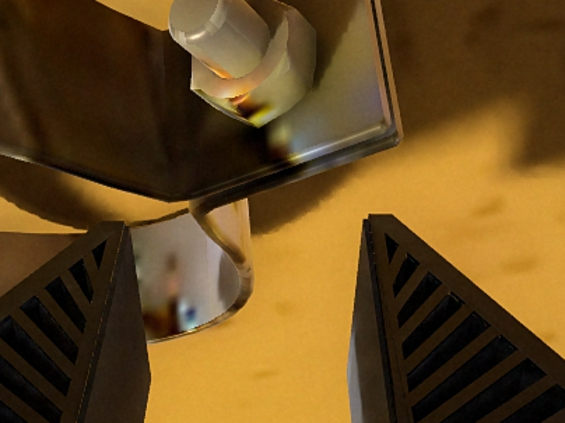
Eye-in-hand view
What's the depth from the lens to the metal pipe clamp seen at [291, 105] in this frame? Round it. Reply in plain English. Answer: In this image, the depth of the metal pipe clamp seen at [291, 105] is roughly 3 inches.
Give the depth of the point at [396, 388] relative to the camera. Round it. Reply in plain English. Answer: The picture puts the point at [396, 388] at a depth of 3 inches.
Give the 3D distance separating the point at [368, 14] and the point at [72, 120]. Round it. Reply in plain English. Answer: distance from the point at [368, 14] to the point at [72, 120] is roughly 1 inch
